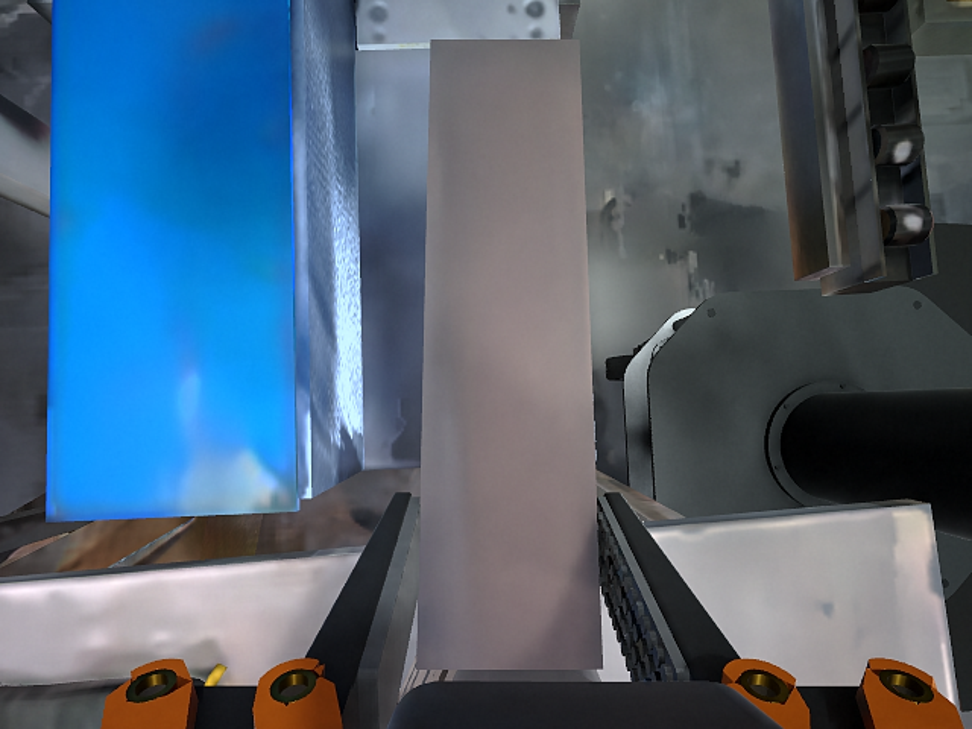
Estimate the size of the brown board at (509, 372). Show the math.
True size ≈ 17.4 cm
Opposite edges: (509, 39), (509, 669)
Apparent size = 669 − 39 = 630 px
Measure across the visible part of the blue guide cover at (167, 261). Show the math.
True size ≈ 9.8 cm
Opposite edges: (48, 261), (294, 261)
Apparent size = 294 − 48 = 246 px
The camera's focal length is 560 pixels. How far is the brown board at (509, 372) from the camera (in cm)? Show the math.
Depth = focal length × true size / apparent size = 560 × 17.4 / 630 = 15.5 cm
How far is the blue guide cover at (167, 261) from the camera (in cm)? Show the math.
Depth = focal length × true size / apparent size = 560 × 9.8 / 246 = 22.3 cm
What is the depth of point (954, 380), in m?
0.827
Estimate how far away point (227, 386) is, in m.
0.221
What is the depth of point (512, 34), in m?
0.334
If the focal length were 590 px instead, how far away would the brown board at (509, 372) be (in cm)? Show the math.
Depth = focal length × true size / apparent size = 590 × 17.4 / 630 = 16.3 cm
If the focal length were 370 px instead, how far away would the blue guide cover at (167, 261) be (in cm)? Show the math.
Depth = focal length × true size / apparent size = 370 × 9.8 / 246 = 14.7 cm
